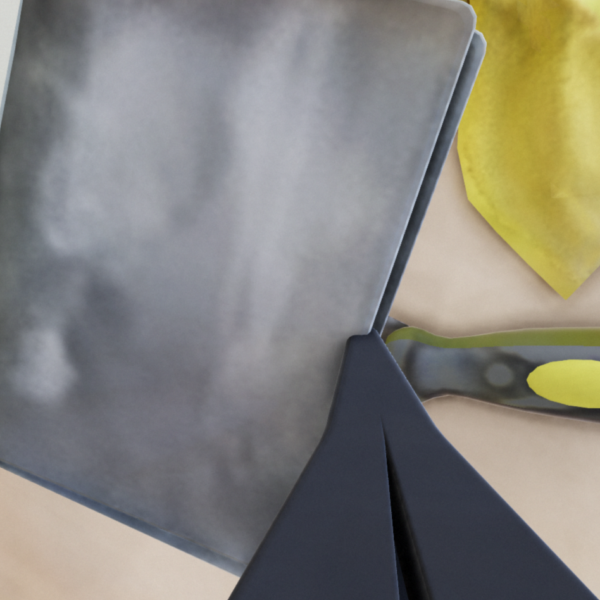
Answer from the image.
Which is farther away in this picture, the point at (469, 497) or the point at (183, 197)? the point at (183, 197)
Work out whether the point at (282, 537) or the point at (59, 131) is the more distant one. the point at (59, 131)
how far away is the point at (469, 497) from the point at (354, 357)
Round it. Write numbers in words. four centimetres
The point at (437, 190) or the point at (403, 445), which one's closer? the point at (403, 445)
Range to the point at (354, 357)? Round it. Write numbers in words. ten centimetres
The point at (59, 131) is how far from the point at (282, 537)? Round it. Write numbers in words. eight centimetres
